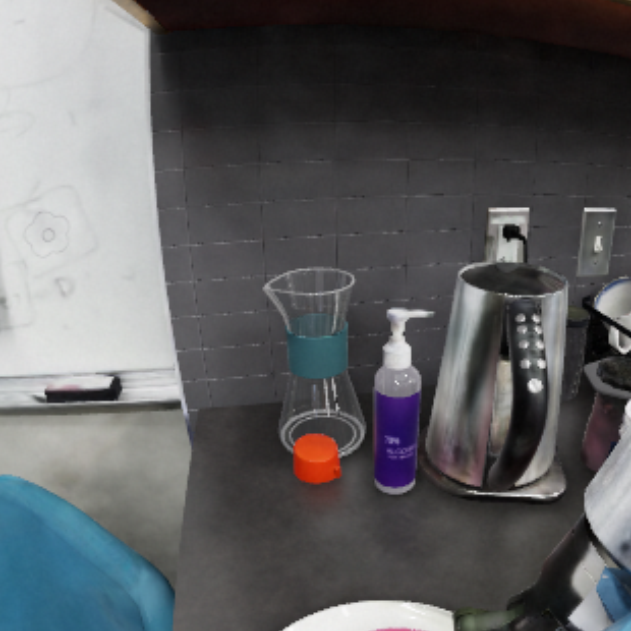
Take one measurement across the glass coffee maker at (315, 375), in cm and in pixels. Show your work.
Actual size ~ 19.8 cm
Opposite edges: (307, 268), (320, 435)
Apparent size = sqrt((320 - 307)**2 + (435 - 268)**2) = 168 px
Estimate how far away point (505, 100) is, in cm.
63.5
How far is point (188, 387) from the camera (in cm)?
66.7
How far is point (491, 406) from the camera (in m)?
0.48
